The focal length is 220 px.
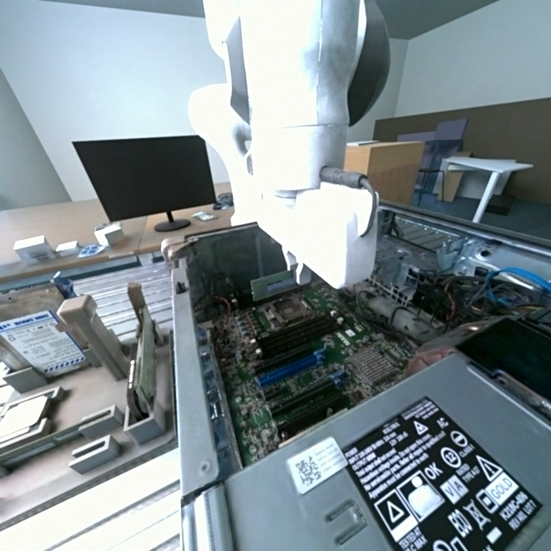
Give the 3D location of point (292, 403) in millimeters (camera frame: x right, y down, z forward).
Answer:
(21, 153, 259)

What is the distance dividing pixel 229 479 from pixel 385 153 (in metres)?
1.365

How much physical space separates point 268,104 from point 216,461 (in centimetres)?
23.2

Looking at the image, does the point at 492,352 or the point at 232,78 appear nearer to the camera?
the point at 492,352

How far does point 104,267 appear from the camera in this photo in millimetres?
952

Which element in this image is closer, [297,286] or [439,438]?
[439,438]

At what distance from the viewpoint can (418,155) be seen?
1.196 meters

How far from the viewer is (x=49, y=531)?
0.673ft

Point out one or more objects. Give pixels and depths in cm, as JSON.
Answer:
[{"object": "silver cpu", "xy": [34, 412], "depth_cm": 27.9}, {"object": "screen", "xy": [150, 186], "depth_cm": 104.9}, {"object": "white carton", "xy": [27, 251], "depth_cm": 86.8}, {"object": "ram stick", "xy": [40, 446], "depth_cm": 24.4}]

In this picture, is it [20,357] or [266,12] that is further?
[20,357]

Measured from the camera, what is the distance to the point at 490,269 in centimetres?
31.2

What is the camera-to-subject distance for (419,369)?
0.186m

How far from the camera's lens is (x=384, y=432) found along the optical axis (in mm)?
113

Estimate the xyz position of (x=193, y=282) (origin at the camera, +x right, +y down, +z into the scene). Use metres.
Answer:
(-0.140, 0.012, 0.371)

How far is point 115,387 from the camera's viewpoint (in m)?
0.319

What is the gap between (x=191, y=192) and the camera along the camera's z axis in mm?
1147

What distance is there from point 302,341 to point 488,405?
0.237 meters

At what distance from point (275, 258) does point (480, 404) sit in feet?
1.214
